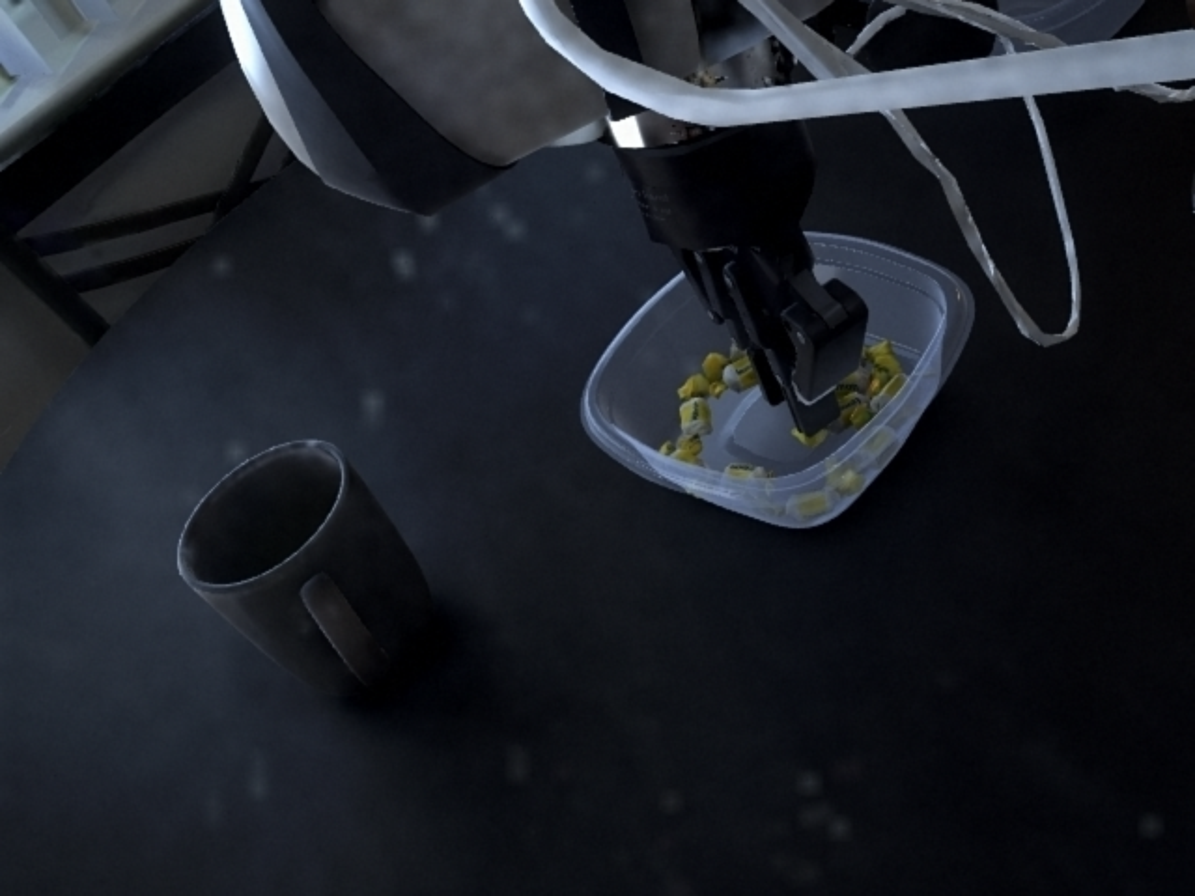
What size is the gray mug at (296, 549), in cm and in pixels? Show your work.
True size ~ 12.9 cm
Edges: (225, 478), (410, 663)
Apparent size = sqrt((410 - 225)**2 + (663 - 478)**2) = 262 px
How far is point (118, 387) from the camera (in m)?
0.889
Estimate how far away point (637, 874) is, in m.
0.448
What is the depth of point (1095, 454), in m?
0.506
